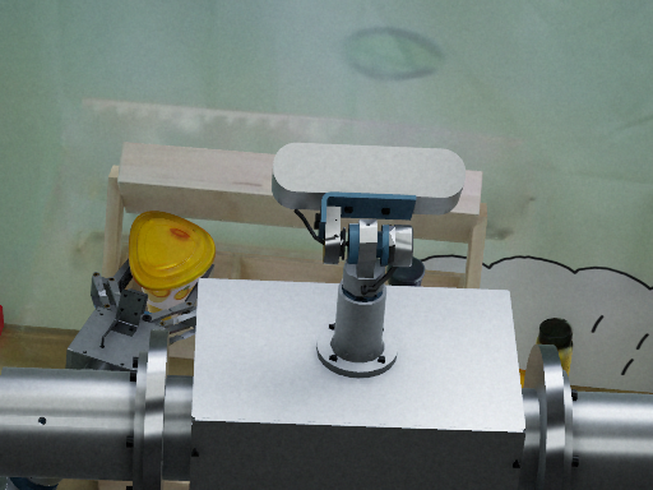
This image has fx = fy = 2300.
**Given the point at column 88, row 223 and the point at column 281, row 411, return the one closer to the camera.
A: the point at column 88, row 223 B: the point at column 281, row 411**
B

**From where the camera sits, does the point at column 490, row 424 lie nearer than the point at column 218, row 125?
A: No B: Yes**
B

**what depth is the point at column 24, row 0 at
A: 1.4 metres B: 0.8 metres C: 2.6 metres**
C

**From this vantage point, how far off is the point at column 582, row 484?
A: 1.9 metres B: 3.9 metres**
A

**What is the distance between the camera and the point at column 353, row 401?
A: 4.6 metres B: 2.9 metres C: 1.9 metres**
C

